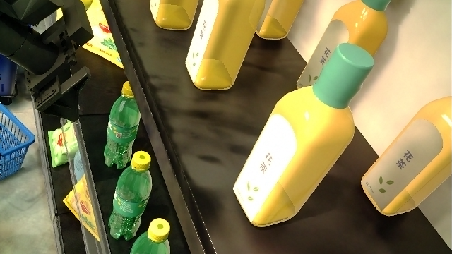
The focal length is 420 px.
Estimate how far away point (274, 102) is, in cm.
57.8
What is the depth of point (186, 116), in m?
0.50
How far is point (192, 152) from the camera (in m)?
0.47
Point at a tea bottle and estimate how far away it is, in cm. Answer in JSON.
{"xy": [422, 160], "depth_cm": 42.7}
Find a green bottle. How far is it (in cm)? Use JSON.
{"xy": [138, 174], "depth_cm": 70.3}
